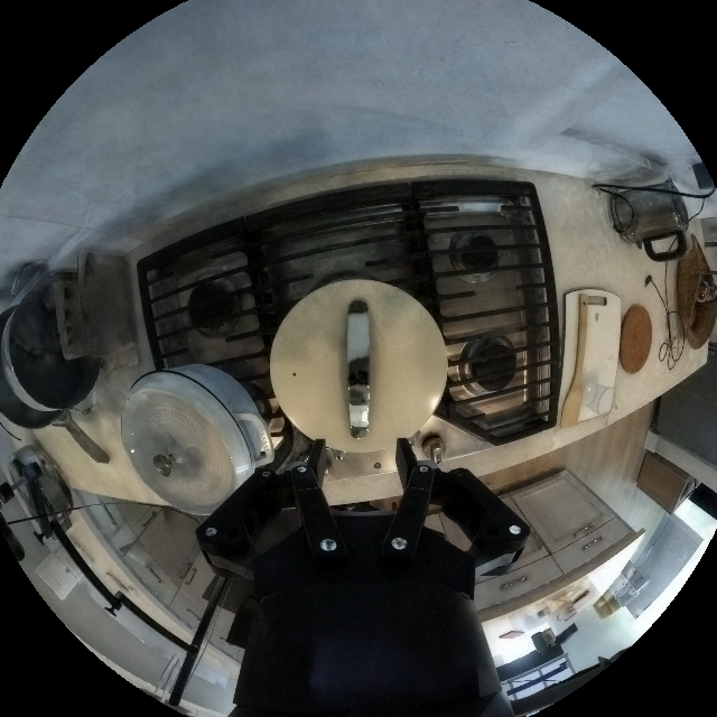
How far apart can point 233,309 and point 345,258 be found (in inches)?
8.69

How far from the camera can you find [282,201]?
0.41m

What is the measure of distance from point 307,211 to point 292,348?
0.23 meters

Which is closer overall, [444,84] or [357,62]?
[357,62]

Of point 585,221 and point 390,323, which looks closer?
point 390,323

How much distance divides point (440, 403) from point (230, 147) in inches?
19.08

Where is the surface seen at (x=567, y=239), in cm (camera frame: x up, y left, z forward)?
(24.8, -43.5, 41.4)

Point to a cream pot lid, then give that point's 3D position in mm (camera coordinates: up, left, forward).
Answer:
(355,385), at (-27, 3, 270)

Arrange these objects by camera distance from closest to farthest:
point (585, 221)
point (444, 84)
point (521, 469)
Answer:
point (444, 84)
point (585, 221)
point (521, 469)

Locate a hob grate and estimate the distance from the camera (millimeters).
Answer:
[468,186], 359 millimeters

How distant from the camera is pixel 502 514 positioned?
9.4cm

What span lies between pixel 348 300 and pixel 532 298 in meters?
0.38

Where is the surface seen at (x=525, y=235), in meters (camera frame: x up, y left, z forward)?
(0.231, -0.316, 0.412)

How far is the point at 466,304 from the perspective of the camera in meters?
0.46

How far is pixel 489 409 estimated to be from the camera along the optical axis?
0.50 m

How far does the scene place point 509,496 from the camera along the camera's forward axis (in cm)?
146.8

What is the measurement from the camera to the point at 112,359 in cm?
45.2

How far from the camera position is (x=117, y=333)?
0.40 metres

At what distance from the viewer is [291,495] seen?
130 millimetres
